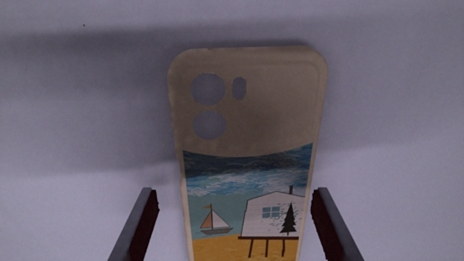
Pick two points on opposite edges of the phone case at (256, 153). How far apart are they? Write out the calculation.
Actual size: about 8.0 cm
Edges: (175, 153), (315, 153)
Apparent size = 315 - 175 = 140 px
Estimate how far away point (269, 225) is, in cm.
18.7
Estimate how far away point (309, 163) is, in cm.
16.6
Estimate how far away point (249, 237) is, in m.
0.190
